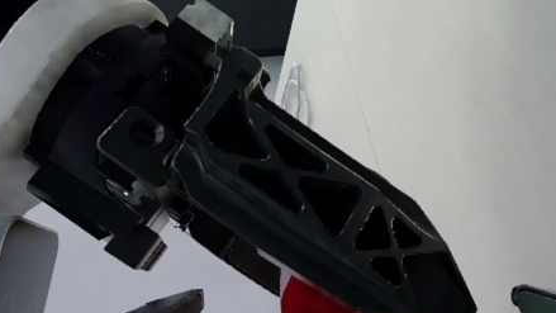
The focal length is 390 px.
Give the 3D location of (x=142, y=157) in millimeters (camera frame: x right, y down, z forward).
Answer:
(-27, 0, 79)

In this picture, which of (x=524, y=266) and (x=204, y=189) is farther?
(x=524, y=266)

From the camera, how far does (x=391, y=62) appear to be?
36.2 cm

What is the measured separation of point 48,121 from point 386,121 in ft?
1.06

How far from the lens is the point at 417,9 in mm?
319

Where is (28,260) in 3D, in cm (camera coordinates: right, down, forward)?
(-6.1, 2.6, 9.6)

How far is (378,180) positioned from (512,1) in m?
0.20

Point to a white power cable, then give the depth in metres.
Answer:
(295, 66), 0.673 metres

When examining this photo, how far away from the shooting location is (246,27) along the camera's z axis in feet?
3.26

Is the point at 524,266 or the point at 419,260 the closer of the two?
the point at 419,260

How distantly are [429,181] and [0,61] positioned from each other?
0.29 m

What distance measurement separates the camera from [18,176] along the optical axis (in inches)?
3.99

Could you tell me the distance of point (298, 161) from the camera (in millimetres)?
82

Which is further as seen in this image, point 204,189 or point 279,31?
point 279,31

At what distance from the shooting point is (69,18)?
8.6 cm

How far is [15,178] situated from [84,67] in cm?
3.7

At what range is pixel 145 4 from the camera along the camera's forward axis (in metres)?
0.10

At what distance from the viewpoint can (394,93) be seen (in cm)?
35.8
